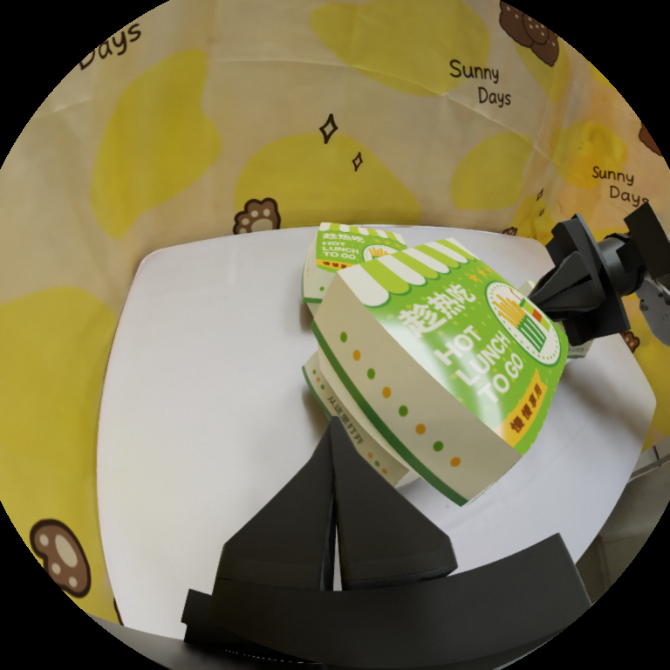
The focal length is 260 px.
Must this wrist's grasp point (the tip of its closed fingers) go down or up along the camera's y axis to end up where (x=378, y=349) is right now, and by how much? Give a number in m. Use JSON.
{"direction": "up", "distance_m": 0.036}

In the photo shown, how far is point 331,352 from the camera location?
0.372ft

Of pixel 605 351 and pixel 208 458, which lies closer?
pixel 208 458

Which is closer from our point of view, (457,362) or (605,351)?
(457,362)

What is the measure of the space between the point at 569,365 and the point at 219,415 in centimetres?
48.0

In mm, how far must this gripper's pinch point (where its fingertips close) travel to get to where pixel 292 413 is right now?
115

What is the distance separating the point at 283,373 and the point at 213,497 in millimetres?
129

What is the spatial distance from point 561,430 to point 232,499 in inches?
14.43

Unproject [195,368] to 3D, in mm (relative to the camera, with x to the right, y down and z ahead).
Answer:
(-137, 33, 227)

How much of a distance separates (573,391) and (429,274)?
1.166 feet

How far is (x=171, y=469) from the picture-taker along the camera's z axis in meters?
0.164

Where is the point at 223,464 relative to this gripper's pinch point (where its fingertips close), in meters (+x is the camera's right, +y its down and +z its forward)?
(-0.090, 0.064, 0.069)

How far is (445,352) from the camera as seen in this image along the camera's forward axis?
85mm

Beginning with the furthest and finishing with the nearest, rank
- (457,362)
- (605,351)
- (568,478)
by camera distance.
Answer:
(605,351) > (568,478) > (457,362)

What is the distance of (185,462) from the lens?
171 millimetres

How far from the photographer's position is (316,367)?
17.6 cm

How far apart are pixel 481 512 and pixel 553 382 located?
16.1 centimetres

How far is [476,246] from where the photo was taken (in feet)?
1.510

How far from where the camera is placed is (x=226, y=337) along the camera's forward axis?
255 millimetres

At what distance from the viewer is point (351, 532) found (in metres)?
0.037

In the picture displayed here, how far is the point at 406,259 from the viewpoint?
120 millimetres

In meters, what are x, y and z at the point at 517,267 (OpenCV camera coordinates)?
(0.391, -0.145, 0.441)

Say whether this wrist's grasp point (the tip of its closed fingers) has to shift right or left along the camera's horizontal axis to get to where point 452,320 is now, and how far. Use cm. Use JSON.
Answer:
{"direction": "right", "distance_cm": 4.5}

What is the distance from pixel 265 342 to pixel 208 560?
0.211 meters

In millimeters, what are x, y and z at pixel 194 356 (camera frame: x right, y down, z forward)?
(-143, 22, 236)

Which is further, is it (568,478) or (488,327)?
(568,478)

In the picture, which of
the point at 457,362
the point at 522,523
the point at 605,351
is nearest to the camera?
the point at 457,362
